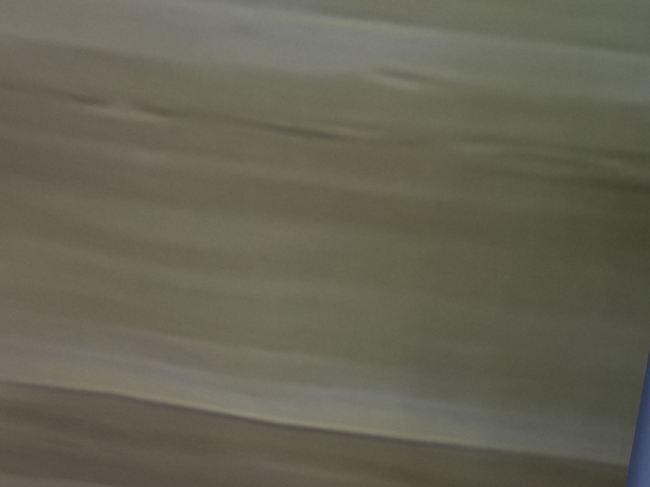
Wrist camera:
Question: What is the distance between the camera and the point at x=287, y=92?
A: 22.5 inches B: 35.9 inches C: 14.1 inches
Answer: C: 14.1 inches

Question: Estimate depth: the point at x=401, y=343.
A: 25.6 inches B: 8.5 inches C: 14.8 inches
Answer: C: 14.8 inches

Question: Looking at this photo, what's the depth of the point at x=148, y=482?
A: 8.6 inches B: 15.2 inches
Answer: B: 15.2 inches

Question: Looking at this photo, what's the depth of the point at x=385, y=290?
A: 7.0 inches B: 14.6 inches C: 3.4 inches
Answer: B: 14.6 inches

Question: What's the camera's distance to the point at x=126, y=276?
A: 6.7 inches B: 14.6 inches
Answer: B: 14.6 inches

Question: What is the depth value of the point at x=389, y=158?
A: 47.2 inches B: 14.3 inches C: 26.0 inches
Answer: B: 14.3 inches

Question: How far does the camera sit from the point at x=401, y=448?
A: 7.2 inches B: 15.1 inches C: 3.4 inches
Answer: B: 15.1 inches

